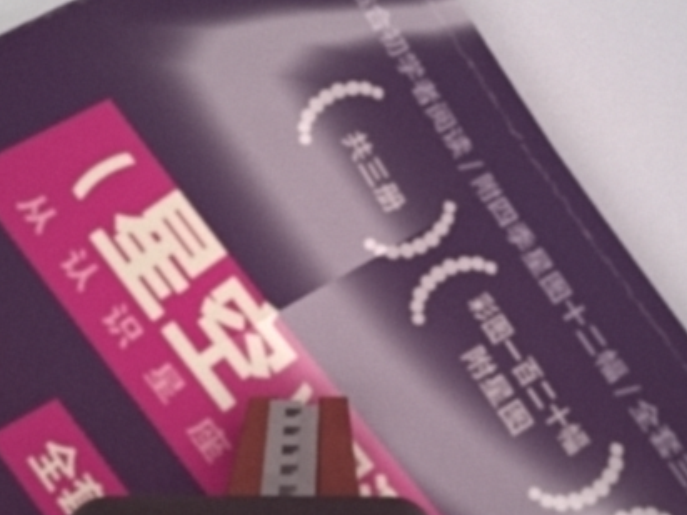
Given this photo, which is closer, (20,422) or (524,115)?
(20,422)

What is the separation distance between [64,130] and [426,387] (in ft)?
0.214

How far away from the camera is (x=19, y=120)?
16.7cm

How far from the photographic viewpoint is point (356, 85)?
0.578ft

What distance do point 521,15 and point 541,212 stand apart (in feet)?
0.156

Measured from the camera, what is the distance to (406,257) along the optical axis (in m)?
0.171

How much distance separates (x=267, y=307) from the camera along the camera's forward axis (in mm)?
166

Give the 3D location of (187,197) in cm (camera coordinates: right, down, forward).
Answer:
(-2.3, -0.9, 16.9)

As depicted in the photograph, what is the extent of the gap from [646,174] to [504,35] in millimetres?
36

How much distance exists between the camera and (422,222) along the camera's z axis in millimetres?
172

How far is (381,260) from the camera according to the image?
0.558 feet

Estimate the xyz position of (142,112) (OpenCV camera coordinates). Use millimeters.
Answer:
(-30, -22, 170)

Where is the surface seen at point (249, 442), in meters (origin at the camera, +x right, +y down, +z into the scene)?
(-0.012, 0.023, 0.141)

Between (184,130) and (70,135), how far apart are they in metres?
0.017

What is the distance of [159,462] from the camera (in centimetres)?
15.7

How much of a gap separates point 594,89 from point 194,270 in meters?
0.080

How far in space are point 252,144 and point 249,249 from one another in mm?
16

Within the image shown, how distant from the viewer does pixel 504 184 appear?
176mm

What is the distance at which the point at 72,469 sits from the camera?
0.156 metres

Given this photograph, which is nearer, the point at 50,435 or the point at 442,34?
the point at 50,435
